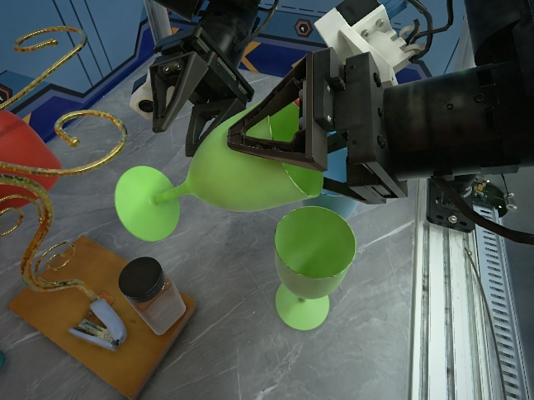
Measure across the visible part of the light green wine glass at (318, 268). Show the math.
Physical size ≈ 7.5 cm
Edge pixels: (276, 268), (348, 268)
Apparent size = 348 - 276 = 72 px
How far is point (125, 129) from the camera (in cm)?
19.9
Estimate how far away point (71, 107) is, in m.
0.73
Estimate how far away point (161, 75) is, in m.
0.33
